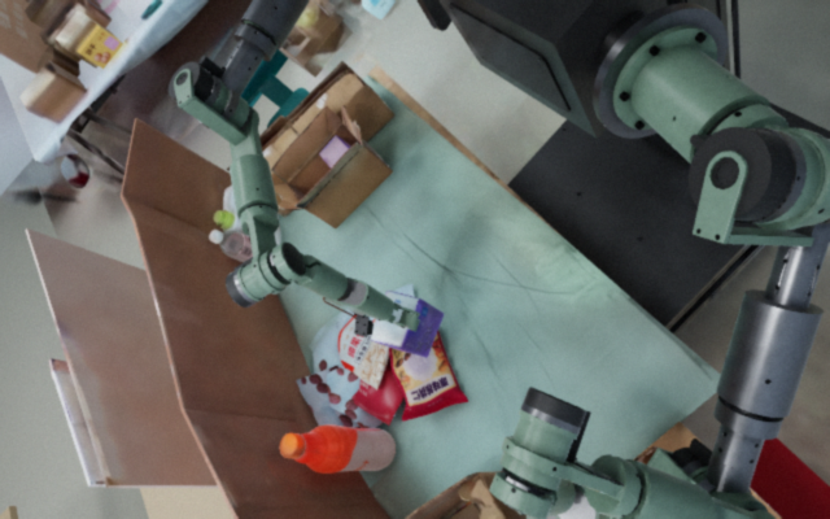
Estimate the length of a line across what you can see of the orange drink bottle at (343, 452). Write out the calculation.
Real size ≈ 8.0 cm
Edges: (343, 427), (343, 470)
Size in the image = 470 − 427 = 43 px
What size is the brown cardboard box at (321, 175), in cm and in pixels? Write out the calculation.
Real size ≈ 25.1 cm
Edges: (288, 210), (361, 136)
Size in the image = √((361 − 288)² + (210 − 136)²) = 104 px
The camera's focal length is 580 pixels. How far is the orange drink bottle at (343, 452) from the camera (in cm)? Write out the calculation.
Depth = focal length × real size ÷ size in the image = 580 × 8.0 ÷ 43 = 107.9 cm
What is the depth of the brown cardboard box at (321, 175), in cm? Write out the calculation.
Depth = focal length × real size ÷ size in the image = 580 × 25.1 ÷ 104 = 140.0 cm
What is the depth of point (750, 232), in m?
0.555
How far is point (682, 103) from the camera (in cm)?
61.7
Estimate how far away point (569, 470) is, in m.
0.522
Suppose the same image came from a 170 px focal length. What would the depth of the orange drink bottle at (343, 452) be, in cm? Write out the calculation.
Depth = focal length × real size ÷ size in the image = 170 × 8.0 ÷ 43 = 31.6 cm
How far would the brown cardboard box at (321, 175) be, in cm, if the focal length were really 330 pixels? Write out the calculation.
Depth = focal length × real size ÷ size in the image = 330 × 25.1 ÷ 104 = 79.6 cm
